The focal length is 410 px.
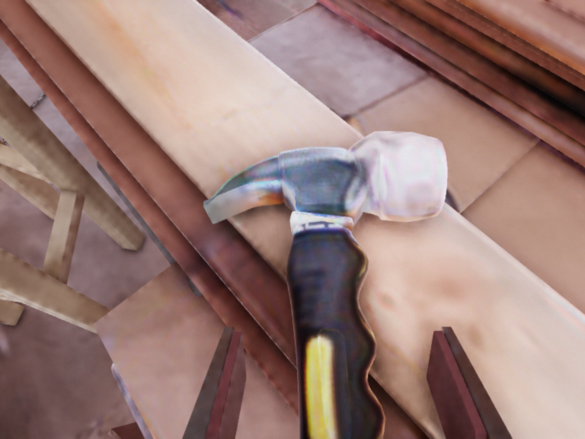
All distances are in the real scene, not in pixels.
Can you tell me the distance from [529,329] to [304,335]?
0.09 meters

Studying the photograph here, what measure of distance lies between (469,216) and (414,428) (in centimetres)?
11.6

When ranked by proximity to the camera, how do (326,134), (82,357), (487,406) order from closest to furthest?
(487,406) → (326,134) → (82,357)

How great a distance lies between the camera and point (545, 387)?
152mm

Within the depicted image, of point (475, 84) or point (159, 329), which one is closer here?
point (159, 329)

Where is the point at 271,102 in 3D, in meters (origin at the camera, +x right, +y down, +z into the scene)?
(-0.011, -0.065, 0.226)

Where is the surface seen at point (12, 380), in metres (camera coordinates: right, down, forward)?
(-0.475, 0.274, 0.717)

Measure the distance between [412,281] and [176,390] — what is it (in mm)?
132

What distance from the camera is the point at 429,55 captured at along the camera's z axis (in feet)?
0.84

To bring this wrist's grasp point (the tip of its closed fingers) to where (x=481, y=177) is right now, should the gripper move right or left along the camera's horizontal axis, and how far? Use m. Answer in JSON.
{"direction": "right", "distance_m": 0.091}

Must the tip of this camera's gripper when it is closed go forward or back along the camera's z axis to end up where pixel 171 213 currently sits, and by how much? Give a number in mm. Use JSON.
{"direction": "forward", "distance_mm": 62}

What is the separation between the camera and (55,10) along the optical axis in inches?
10.68

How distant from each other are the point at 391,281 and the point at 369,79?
0.15m

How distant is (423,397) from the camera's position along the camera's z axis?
0.503ft

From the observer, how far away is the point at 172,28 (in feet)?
0.85

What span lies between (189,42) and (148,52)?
0.081ft

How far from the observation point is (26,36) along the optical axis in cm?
28.0

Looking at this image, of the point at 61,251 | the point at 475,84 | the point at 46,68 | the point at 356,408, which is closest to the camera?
the point at 356,408

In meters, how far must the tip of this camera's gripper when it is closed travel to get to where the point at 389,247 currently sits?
0.06

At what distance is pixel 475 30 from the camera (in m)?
0.23

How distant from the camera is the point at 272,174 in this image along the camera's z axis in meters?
0.18

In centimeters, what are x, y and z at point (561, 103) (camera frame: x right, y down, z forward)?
(14.8, -6.4, 21.6)

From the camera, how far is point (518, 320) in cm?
16.4

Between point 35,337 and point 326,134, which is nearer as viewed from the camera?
point 326,134

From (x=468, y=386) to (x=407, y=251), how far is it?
0.235 ft

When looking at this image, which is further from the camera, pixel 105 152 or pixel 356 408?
pixel 105 152

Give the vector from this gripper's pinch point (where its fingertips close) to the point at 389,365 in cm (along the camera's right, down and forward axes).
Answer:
(2.2, 0.8, 1.0)
